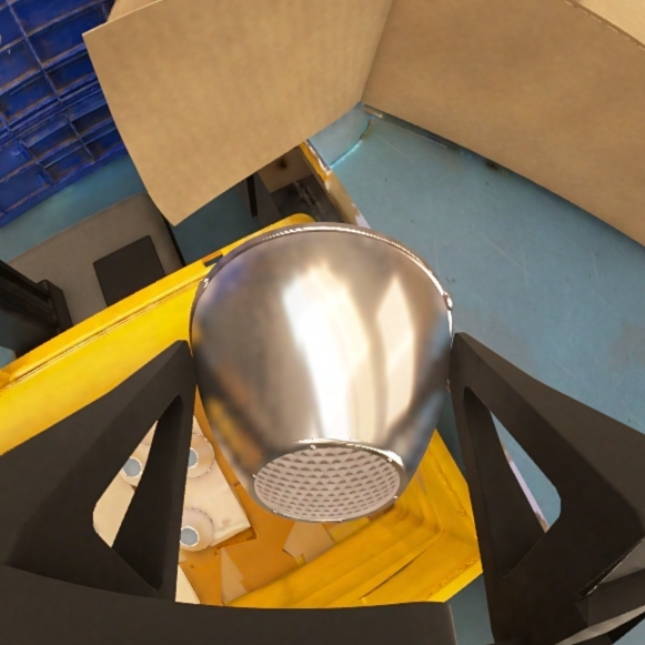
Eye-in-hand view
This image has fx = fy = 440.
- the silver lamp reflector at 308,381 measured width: 55 millimeters
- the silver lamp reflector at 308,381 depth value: 76 millimeters
